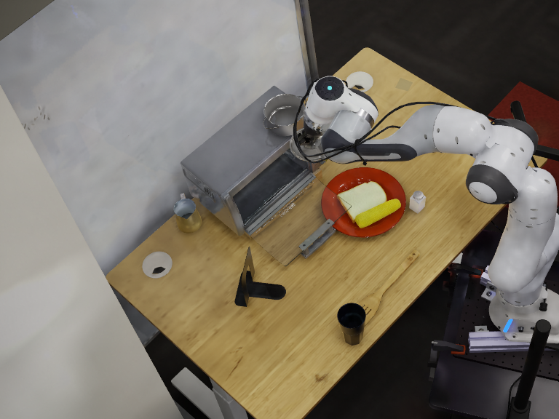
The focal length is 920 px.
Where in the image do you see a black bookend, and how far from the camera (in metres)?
(266, 289), 2.693 metres

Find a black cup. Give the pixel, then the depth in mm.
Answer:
(352, 318), 2551 mm

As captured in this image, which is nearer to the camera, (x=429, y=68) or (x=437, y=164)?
(x=437, y=164)

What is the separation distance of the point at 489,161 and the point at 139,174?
1.10m

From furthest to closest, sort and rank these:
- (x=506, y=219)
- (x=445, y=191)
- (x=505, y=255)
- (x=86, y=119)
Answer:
(x=506, y=219) → (x=445, y=191) → (x=86, y=119) → (x=505, y=255)

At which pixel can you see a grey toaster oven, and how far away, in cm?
[256, 159], 265.6 cm

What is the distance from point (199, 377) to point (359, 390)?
604 mm

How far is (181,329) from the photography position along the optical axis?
8.698 ft

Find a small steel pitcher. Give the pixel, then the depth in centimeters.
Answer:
[190,222], 279.1 centimeters

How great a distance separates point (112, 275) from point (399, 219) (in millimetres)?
878

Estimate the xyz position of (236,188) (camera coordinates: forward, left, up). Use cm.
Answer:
(261.6, 12.3, 6.1)

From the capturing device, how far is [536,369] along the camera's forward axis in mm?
2265

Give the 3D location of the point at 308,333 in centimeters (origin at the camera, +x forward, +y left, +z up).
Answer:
(260.2, -8.1, -35.0)

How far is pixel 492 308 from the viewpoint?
101.98 inches

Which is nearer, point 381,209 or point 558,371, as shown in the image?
point 558,371

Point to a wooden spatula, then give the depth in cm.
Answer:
(375, 301), 262.7 cm

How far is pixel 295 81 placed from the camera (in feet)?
10.20

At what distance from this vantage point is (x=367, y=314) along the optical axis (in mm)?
2617

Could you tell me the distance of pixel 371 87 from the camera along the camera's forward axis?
3.08 metres

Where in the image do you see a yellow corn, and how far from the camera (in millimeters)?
(370, 214), 2747 millimeters

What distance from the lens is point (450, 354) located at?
262.2 centimetres

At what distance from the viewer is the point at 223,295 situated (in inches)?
106.22

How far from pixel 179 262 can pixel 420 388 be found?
1109mm
